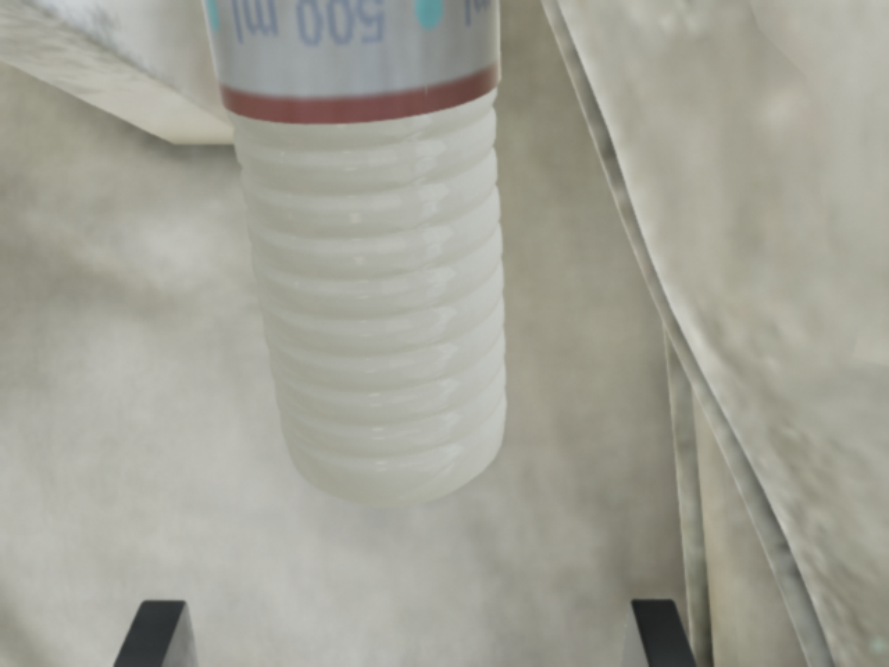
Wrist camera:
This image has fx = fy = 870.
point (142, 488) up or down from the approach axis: Down.
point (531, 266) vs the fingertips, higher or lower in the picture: Higher.
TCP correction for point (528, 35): Right by 1.2 in; up by 3.1 in.
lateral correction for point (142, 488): Left.
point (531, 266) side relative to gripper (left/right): Right.
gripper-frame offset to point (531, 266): Right by 1.2 in; up by 0.8 in; forward by 4.5 in.
